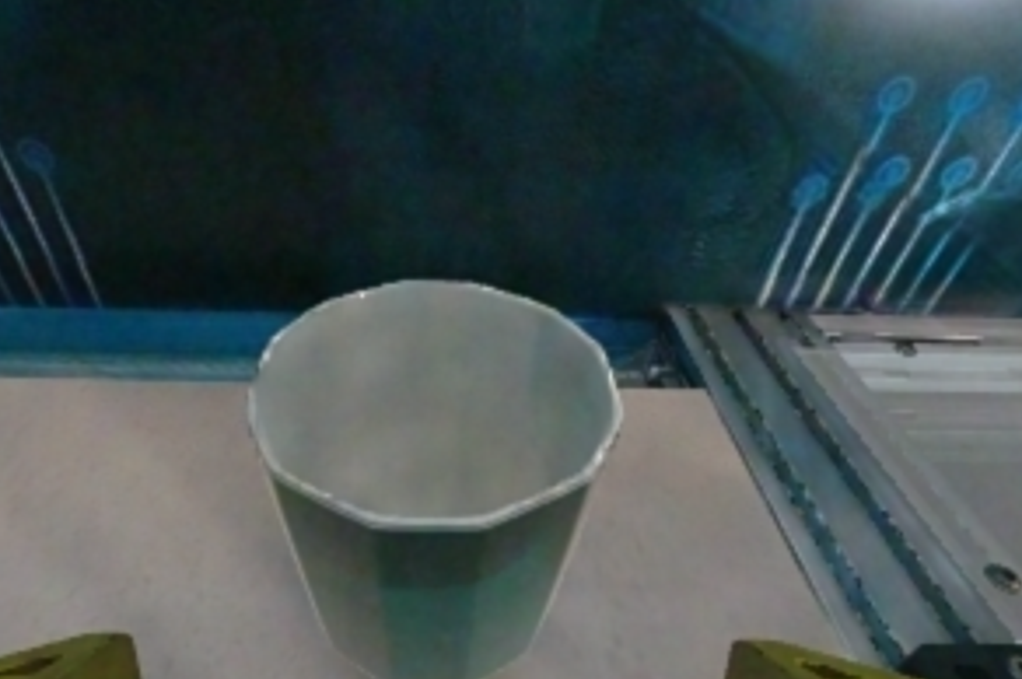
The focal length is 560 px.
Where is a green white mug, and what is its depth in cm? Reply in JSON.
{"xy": [481, 495], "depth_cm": 20.5}
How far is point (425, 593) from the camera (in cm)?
11.4
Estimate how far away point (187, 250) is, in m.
0.337
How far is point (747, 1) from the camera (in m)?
0.256
